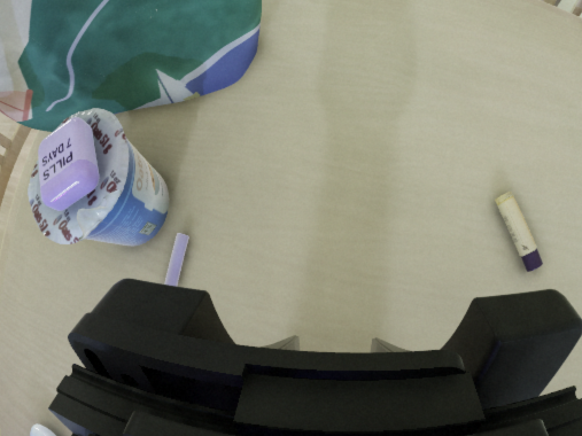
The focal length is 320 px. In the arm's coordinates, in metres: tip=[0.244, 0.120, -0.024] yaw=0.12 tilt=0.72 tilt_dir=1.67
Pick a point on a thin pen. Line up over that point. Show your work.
Thin pen: pixel (180, 241)
Spot straight below the gripper: (333, 327)
Error right in the picture ≈ -0.119 m
Error up in the picture ≈ 0.056 m
Picture right, in the arm's axes = (cos(yaw), sin(yaw)) = (cos(0.12), sin(0.12)) = (0.993, 0.120)
Picture up, in the arm's axes = (-sin(yaw), cos(yaw)) = (-0.120, 0.993)
Move = error right × picture right + error up × picture up = -0.119 × (0.993, 0.120) + 0.056 × (-0.120, 0.993) = (-0.125, 0.041) m
New position = tip + move = (0.244, 0.120) + (-0.125, 0.041) = (0.119, 0.161) m
Distance to move = √((-0.125)² + 0.041²) = 0.132 m
Lined up to begin with (within 0.02 m)? 0.132 ≥ 0.02, so no
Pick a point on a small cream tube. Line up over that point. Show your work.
Small cream tube: pixel (517, 226)
Spot straight below the gripper: (333, 327)
Error right in the picture ≈ 0.145 m
Error up in the picture ≈ 0.073 m
Picture right, in the arm's axes = (cos(yaw), sin(yaw)) = (cos(0.12), sin(0.12)) = (0.993, 0.120)
Picture up, in the arm's axes = (-sin(yaw), cos(yaw)) = (-0.120, 0.993)
Move = error right × picture right + error up × picture up = 0.145 × (0.993, 0.120) + 0.073 × (-0.120, 0.993) = (0.135, 0.090) m
New position = tip + move = (0.244, 0.120) + (0.135, 0.090) = (0.379, 0.210) m
Distance to move = √(0.135² + 0.090²) = 0.162 m
Lined up to begin with (within 0.02 m)? 0.162 ≥ 0.02, so no
